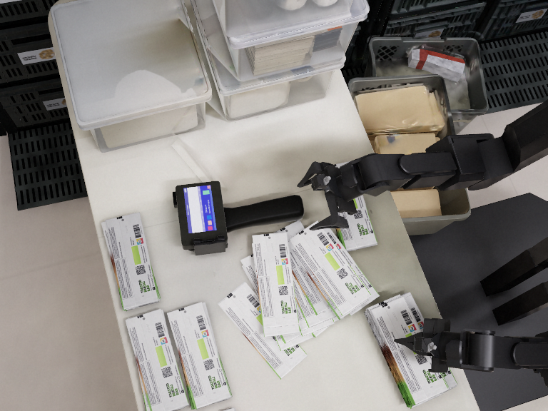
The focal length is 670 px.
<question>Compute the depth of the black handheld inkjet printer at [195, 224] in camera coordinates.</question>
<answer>1.46 m</answer>
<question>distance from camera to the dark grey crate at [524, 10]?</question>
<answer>2.51 m</answer>
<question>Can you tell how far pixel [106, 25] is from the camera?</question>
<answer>1.50 m</answer>
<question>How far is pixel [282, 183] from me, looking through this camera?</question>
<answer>1.58 m</answer>
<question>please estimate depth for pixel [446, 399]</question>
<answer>1.43 m</answer>
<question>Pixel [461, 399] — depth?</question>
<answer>1.43 m</answer>
